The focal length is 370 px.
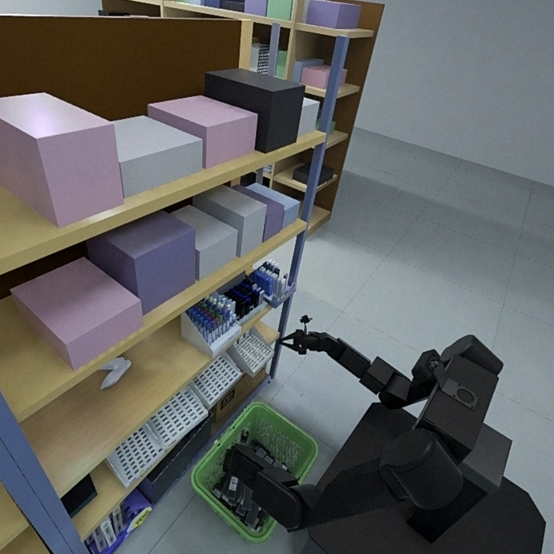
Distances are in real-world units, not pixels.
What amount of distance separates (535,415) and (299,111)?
186.8 centimetres

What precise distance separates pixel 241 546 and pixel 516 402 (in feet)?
4.84

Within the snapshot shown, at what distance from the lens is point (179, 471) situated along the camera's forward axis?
1.36 meters

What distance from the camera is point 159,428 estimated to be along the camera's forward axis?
1195 millimetres

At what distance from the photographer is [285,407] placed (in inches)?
67.25

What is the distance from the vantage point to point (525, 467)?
167.3cm

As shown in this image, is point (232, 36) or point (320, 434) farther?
point (320, 434)

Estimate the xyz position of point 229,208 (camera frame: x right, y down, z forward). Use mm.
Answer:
(-133, -187, 984)

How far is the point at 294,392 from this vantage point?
1.78m

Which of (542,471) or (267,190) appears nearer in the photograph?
(267,190)

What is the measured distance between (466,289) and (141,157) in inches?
99.54

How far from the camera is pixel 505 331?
2.34m

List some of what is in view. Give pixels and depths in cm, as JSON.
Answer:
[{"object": "display box", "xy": [210, 351], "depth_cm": 111.7}, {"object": "green basket", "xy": [303, 459], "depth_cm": 142.3}]

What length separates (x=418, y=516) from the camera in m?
1.14

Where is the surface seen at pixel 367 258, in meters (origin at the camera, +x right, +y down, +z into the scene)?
(0.643, -0.143, 2.748)

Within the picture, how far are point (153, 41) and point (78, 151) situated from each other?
473 mm

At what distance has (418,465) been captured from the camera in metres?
0.79

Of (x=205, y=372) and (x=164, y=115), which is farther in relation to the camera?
(x=205, y=372)
